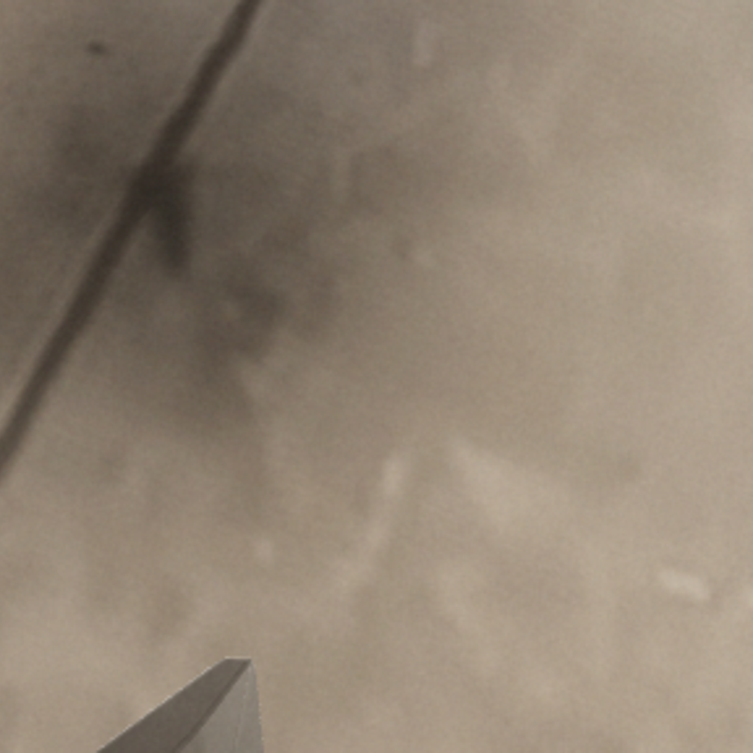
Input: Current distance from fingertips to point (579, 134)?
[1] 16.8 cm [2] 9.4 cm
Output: [1]
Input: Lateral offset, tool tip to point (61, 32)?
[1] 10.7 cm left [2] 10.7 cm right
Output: [1]
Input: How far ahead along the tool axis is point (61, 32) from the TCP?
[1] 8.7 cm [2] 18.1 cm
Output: [2]
